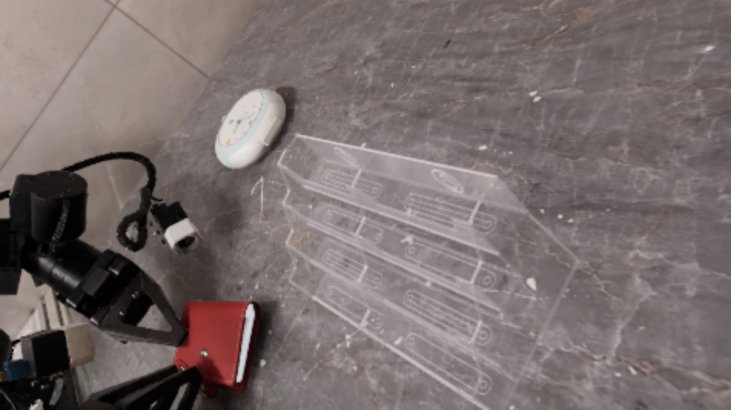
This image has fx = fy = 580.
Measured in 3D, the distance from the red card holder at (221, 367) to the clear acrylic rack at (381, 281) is 19.4 cm.
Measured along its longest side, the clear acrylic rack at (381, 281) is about 22.6 cm.
